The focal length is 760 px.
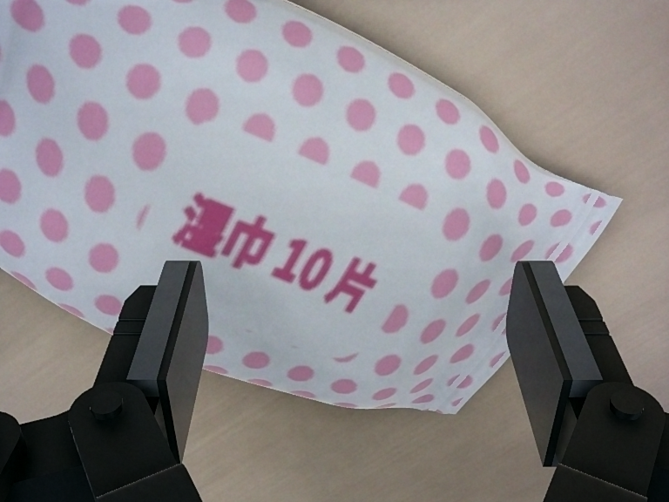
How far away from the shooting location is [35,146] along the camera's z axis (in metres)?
0.184

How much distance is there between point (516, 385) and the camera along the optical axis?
269mm

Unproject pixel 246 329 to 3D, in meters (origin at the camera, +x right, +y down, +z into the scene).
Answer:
(-0.024, 0.021, 0.209)

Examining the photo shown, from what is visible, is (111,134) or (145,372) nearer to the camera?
(145,372)

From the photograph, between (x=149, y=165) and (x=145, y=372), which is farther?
(x=149, y=165)

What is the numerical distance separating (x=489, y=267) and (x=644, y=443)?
0.332 ft

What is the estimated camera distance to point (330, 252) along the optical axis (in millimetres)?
198

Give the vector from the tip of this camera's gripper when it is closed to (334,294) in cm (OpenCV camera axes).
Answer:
(-0.5, 0.2, 4.3)

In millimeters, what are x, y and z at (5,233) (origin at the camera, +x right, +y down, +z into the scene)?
(-84, -5, 195)

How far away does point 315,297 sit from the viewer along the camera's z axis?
0.674 feet

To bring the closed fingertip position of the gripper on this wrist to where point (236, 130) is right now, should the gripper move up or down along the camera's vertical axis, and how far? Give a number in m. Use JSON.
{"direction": "up", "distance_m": 0.038}

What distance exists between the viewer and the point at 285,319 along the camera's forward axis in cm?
20.8

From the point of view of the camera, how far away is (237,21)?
17.0cm

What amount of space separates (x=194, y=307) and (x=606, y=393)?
0.257ft

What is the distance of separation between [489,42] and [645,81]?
4.7cm

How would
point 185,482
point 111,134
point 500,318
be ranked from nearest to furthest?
point 185,482 → point 111,134 → point 500,318

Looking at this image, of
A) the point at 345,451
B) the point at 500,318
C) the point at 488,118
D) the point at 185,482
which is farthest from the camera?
the point at 345,451

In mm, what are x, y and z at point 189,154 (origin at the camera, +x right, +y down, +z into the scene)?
(-34, -23, 179)

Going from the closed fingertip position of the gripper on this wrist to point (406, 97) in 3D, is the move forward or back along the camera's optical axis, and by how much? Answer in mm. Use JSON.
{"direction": "forward", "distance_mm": 21}

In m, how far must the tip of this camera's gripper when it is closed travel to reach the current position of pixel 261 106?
0.050

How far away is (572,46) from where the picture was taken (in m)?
0.204

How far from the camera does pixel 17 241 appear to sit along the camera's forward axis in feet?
0.638

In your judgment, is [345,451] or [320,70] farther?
[345,451]

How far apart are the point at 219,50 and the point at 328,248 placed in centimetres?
5.7

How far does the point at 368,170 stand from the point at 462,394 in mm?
102

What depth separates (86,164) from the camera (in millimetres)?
181

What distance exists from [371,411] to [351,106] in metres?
0.127
